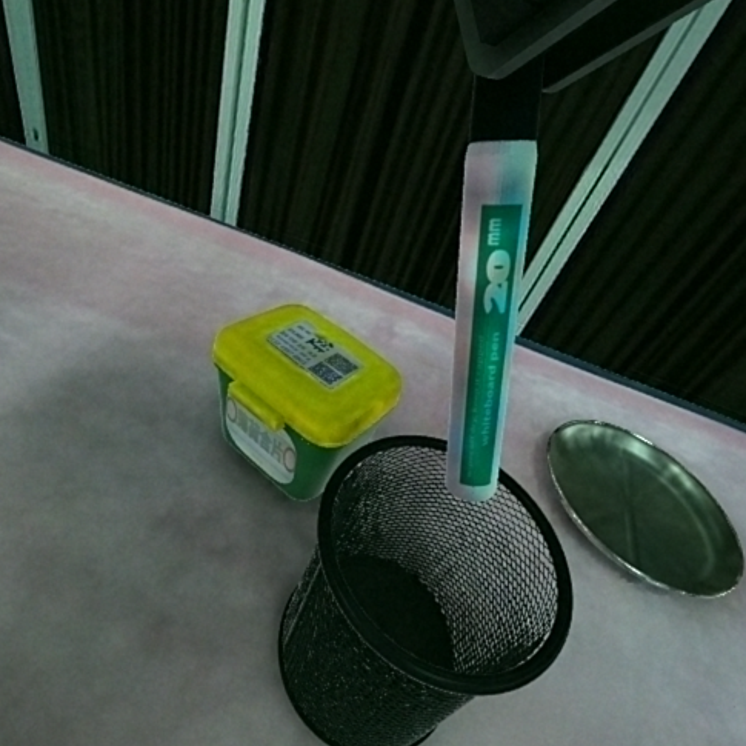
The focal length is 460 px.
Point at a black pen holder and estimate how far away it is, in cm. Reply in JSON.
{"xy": [380, 639], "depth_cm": 12.5}
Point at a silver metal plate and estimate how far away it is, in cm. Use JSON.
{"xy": [700, 540], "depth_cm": 32.2}
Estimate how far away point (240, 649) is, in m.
0.198
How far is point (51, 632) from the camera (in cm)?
18.4
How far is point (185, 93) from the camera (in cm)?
70.6
